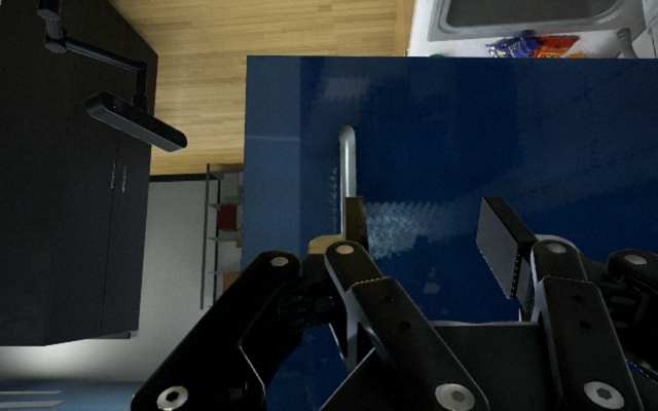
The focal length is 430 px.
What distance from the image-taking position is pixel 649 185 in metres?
0.226

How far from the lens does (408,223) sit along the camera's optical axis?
21.9 centimetres

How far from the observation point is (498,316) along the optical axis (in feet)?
0.693

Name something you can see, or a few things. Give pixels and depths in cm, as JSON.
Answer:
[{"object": "faucet spout", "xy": [628, 50], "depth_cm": 83.8}, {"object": "blue snack bag", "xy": [523, 43], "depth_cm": 119.5}]

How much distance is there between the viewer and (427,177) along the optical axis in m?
0.224

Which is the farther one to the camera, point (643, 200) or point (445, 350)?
point (643, 200)

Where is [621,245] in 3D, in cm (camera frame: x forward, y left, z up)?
(22.0, -14.8, -2.0)

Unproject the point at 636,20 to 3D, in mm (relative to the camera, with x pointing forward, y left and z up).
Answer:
(1135, -807, 486)

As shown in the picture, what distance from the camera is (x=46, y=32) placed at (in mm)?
626

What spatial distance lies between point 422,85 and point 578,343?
17.7 centimetres

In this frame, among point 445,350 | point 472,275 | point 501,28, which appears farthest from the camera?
point 501,28

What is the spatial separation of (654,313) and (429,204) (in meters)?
0.113

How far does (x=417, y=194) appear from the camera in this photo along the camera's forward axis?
222mm

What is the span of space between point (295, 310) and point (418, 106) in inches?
5.93

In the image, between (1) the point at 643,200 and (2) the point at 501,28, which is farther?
(2) the point at 501,28

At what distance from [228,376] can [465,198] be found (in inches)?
6.70

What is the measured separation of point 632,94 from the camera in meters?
0.236

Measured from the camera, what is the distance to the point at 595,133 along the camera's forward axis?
0.231 meters
